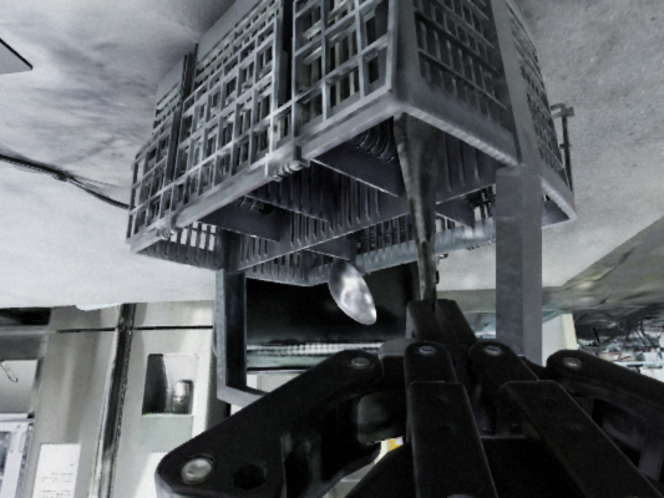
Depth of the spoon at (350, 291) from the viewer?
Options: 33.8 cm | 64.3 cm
33.8 cm
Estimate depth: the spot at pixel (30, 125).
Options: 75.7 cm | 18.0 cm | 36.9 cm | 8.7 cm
36.9 cm
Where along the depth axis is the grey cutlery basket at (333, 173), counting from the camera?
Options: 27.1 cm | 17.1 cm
27.1 cm
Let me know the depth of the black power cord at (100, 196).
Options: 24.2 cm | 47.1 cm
47.1 cm
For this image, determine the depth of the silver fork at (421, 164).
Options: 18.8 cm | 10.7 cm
18.8 cm
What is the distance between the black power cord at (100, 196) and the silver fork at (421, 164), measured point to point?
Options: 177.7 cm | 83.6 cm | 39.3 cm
39.3 cm
